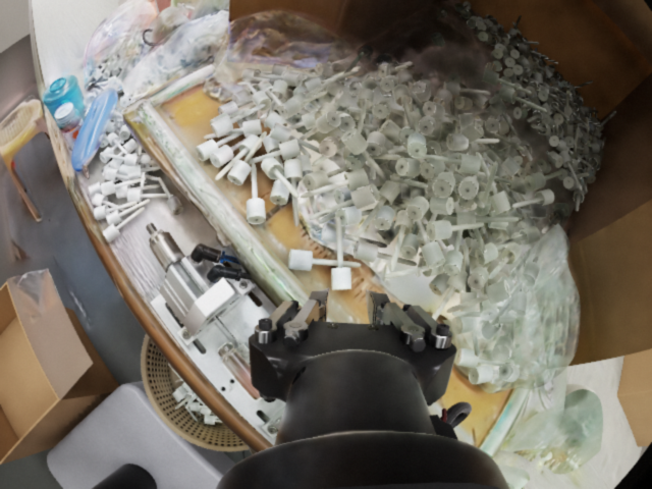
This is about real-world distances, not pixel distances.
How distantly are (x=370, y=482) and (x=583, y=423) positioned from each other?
735 millimetres

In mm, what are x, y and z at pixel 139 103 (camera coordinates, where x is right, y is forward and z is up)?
(-268, 315, 202)

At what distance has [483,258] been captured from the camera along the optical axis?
285mm

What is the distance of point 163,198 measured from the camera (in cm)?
38.6

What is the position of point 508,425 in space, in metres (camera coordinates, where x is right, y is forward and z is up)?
(0.224, 0.252, -0.222)

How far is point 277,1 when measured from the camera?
0.991 ft

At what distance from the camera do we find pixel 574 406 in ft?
1.193

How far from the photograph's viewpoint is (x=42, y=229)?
0.863m

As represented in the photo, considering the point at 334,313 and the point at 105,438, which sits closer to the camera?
the point at 334,313

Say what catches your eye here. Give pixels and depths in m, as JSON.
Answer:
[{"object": "bag", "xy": [574, 436], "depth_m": 0.359}]

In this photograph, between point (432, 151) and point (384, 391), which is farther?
point (432, 151)

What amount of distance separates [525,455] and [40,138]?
7.884 feet

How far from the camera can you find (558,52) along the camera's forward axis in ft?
1.340

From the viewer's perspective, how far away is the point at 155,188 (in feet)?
1.274

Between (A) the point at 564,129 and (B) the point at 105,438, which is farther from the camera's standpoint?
(B) the point at 105,438

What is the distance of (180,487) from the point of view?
0.512 metres

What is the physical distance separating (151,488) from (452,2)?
4.686ft

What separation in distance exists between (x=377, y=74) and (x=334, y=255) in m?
0.264
